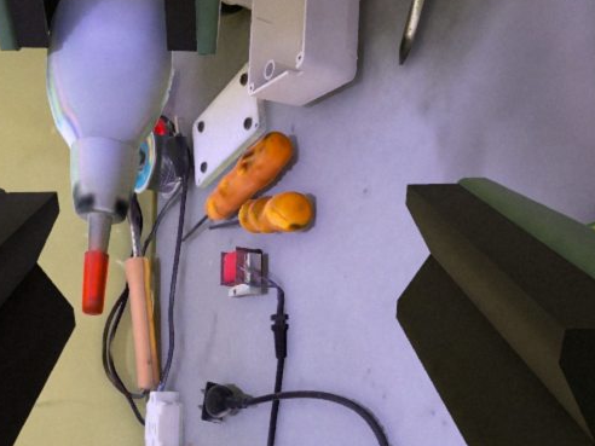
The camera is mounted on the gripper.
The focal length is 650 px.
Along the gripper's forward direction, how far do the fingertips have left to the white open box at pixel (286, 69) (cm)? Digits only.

28.7

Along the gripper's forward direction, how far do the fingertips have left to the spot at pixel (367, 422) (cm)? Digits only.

17.6

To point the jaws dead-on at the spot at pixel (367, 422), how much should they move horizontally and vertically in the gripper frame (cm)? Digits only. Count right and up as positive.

[6.5, -15.0]

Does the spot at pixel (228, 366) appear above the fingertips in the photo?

no

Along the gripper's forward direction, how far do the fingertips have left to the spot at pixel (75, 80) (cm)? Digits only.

7.7

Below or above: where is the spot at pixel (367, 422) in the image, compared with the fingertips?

below

